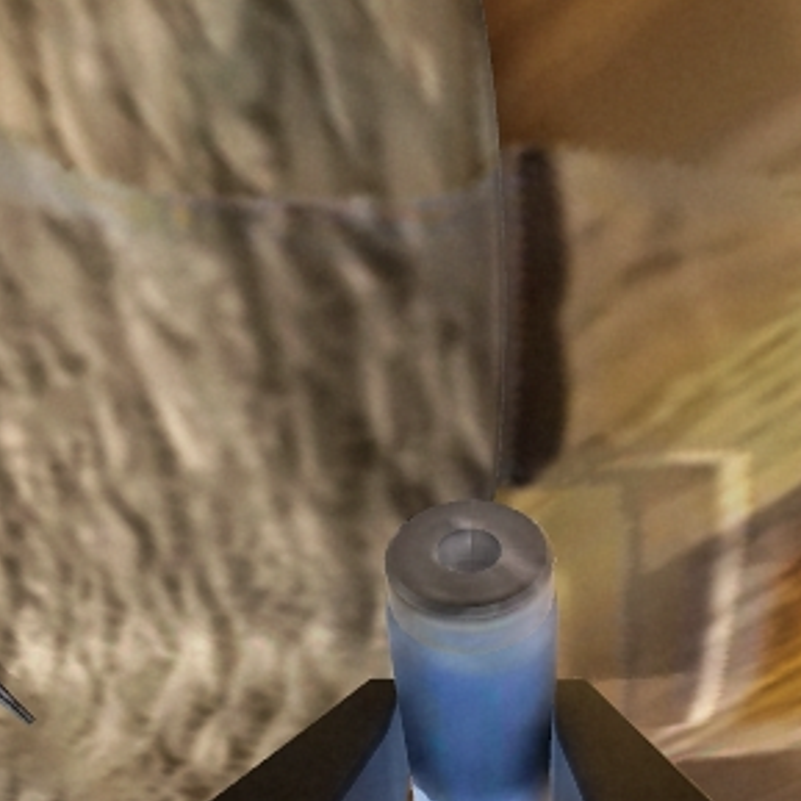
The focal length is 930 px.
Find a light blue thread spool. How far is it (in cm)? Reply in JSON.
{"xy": [455, 694], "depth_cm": 8.4}
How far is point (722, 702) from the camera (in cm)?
14.2
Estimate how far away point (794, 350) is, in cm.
10.3
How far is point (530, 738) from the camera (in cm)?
9.2
